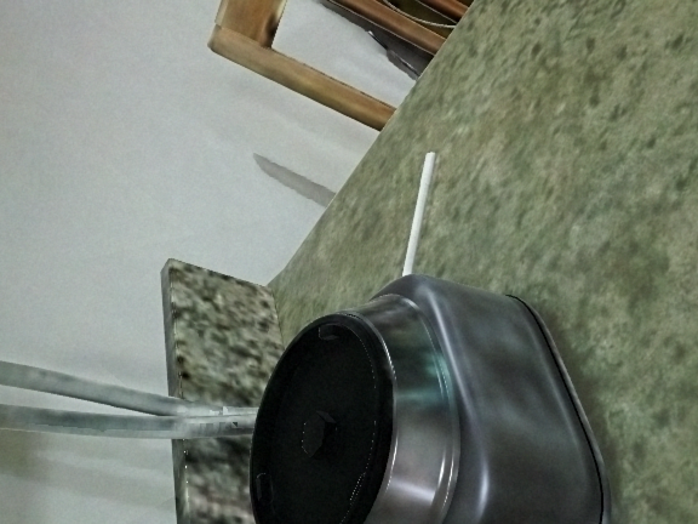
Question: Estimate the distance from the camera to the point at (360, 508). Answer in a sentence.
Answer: The point at (360, 508) appears at a camera distance of 14.3 in.

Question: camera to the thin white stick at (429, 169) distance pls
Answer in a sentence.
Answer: The distance from the camera to the thin white stick at (429, 169) comes out to 23.5 in.

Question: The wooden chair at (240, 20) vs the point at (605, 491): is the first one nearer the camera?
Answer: No

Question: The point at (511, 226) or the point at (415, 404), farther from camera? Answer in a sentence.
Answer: Between the point at (415, 404) and the point at (511, 226), the one that lies farther from the camera is the point at (511, 226).

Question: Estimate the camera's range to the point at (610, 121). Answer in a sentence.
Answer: By my estimate, the point at (610, 121) is 18.3 in from the camera.

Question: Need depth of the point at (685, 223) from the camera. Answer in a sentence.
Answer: The distance from the camera to the point at (685, 223) is 15.8 in.

